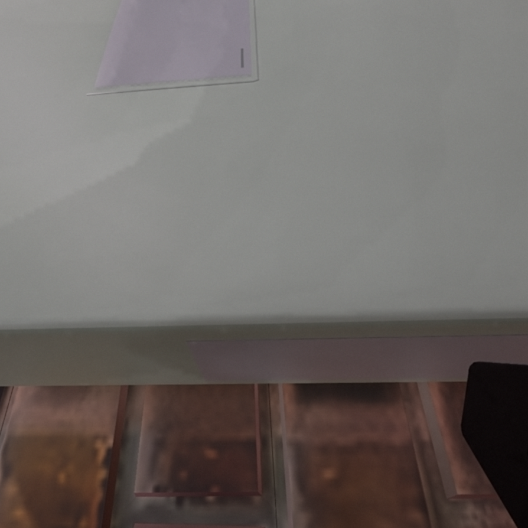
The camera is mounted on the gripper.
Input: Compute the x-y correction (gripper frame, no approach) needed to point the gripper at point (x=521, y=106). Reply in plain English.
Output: It's 8.2 cm right and 6.2 cm up in the gripper's frame.
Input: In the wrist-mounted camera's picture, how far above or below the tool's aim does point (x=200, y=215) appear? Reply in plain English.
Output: 3.3 cm up relative to the gripper axis.
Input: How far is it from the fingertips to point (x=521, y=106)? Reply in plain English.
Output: Point (x=521, y=106) is 11.4 cm away.
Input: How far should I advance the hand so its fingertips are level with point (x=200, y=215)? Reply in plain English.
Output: It's 3.4 cm.
